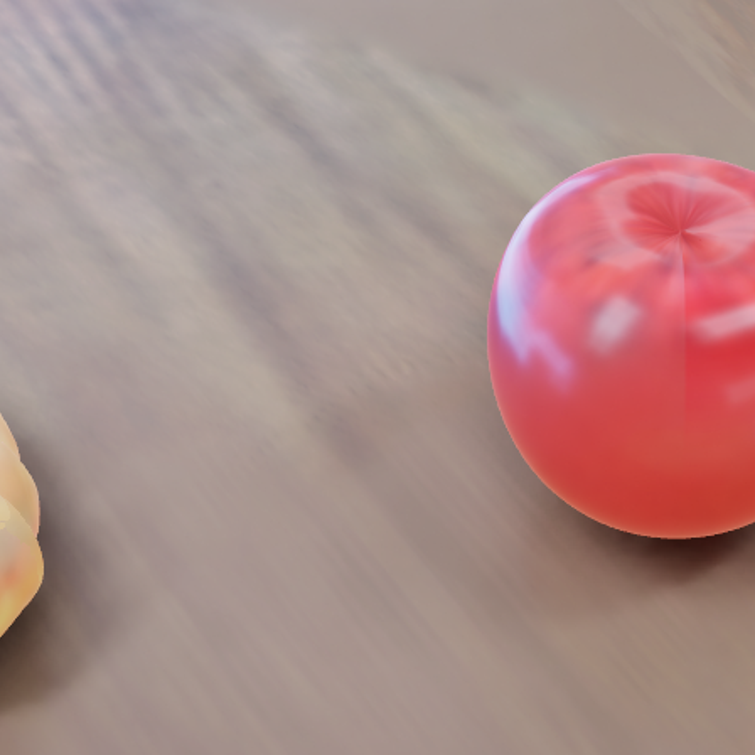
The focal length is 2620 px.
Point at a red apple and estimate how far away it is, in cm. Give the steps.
Position in the image: (659, 364)
Opposite edges: (680, 155), (680, 537)
Size in the image = 537 − 155 = 382 px
Physical size ≈ 4.5 cm
Depth = focal length × physical size / size in the image = 2620 × 4.5 / 382 = 30.9 cm
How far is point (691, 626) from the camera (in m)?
0.312
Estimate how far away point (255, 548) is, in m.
0.323
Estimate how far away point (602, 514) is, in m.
0.307
